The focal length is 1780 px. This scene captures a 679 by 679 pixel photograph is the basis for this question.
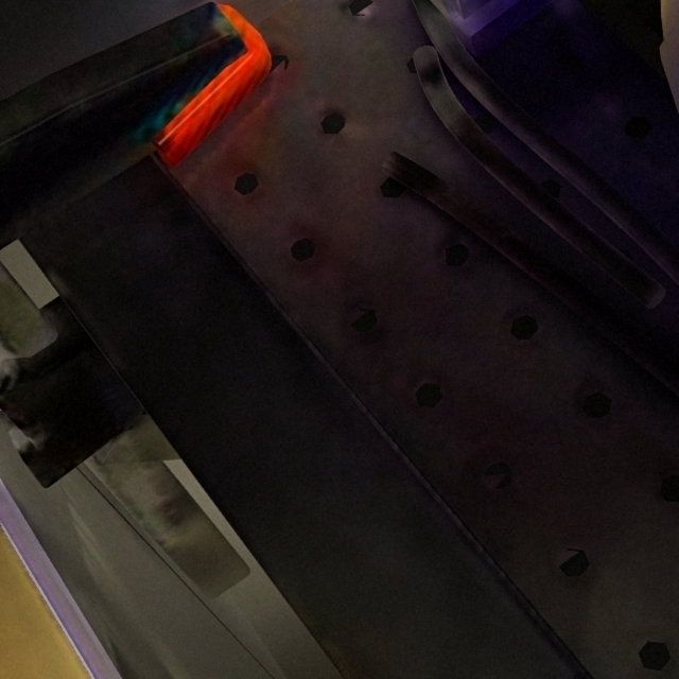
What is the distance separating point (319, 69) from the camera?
0.436 metres

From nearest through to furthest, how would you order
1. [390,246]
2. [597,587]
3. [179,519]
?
[597,587]
[390,246]
[179,519]

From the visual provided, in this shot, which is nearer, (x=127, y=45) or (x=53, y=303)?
(x=127, y=45)

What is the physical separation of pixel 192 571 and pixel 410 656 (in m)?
0.232

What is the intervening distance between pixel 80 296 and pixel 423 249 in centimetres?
9.0

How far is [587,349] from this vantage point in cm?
38.1

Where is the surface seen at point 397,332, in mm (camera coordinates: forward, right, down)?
(395, 13, -2)

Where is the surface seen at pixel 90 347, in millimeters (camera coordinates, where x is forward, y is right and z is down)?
(470, -66, 2)

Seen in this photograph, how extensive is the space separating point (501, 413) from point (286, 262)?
6.6cm

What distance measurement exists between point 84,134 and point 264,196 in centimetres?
4.5

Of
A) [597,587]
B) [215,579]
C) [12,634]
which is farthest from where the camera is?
[215,579]

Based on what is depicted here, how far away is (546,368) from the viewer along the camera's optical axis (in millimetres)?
381

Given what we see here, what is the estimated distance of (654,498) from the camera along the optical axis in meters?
0.361

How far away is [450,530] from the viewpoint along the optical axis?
38.3cm

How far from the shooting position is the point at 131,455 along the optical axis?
51.6cm

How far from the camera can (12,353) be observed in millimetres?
467

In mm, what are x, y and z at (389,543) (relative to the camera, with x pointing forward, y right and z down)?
(385, 11, 44)

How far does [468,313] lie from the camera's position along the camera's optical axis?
0.392 m

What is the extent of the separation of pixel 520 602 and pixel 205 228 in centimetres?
12.7

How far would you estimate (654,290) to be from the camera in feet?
1.224

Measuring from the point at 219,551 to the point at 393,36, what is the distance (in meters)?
0.221

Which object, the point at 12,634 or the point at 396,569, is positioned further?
the point at 396,569

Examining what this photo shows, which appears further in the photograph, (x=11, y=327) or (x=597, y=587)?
(x=11, y=327)
